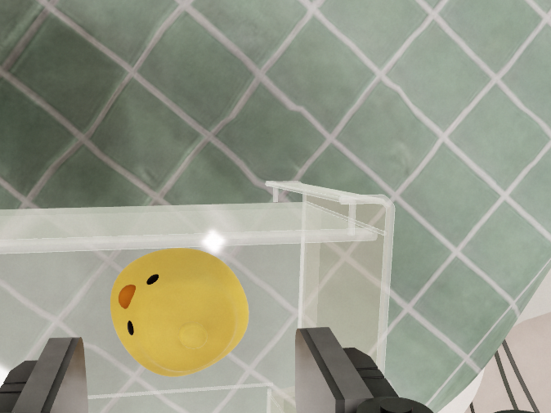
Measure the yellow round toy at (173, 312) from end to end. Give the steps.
Real size ≈ 3.7 cm
Edge pixels: (120, 339), (238, 280)
Size in pixels = √((238 − 120)² + (339 − 280)²) = 132 px
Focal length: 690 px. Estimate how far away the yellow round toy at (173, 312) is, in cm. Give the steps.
Distance from the camera = focal length × real size ÷ size in pixels = 690 × 3.7 ÷ 132 = 19.3 cm
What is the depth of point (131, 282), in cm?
19.0
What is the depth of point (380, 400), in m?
0.11
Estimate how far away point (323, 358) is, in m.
0.13
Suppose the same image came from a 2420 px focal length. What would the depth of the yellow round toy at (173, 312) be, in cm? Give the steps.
Distance from the camera = focal length × real size ÷ size in pixels = 2420 × 3.7 ÷ 132 = 67.8 cm
